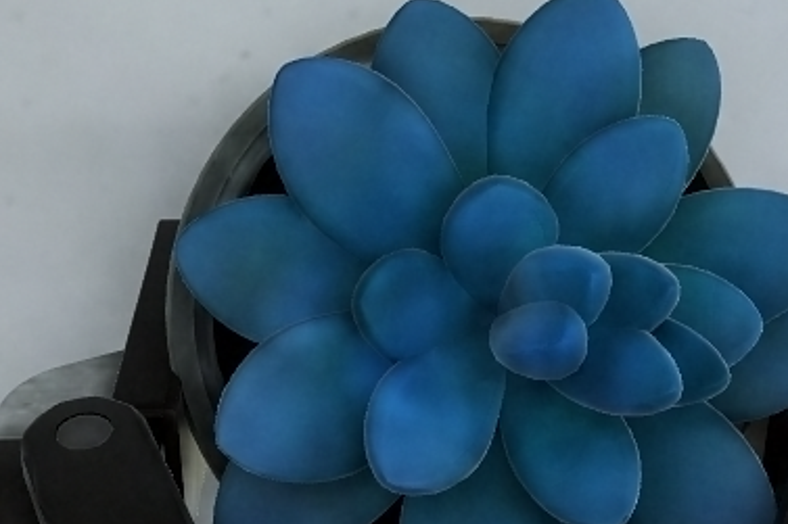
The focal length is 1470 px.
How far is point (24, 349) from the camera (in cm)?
21.0
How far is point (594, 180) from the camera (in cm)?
13.8
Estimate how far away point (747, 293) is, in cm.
13.6
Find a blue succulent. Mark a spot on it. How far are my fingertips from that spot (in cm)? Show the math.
Where the fingertips would meet: pixel (454, 274), depth ~ 18.4 cm
Blue succulent: pixel (433, 310), depth ~ 14.0 cm
Ahead = object depth - fingertip depth = 14.0 - 18.4 = -4.4 cm
Right of the fingertips ~ -0.4 cm
Down from the fingertips ~ 0.0 cm
Straight-line distance = sqrt(ahead**2 + right**2 + down**2) = sqrt((-4.4)**2 + (-0.4)**2 + 0.0**2) = 4.4 cm
